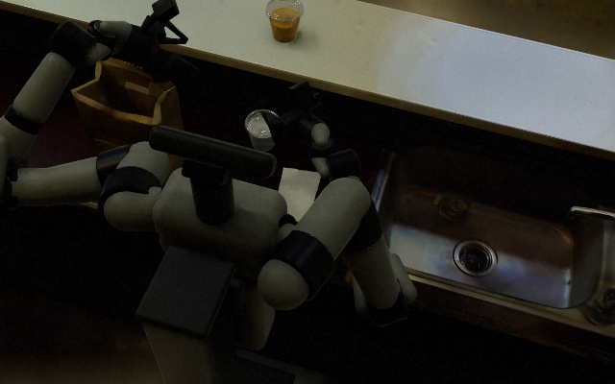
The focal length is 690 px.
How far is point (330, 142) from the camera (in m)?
1.410
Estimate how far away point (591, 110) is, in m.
1.529
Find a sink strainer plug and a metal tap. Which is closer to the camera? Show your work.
Sink strainer plug: pixel (452, 211), depth ≈ 184.9 cm
Metal tap: pixel (601, 213), depth ≈ 134.9 cm
Depths: 134.9 < 184.9
Closer: metal tap
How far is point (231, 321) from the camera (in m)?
1.132
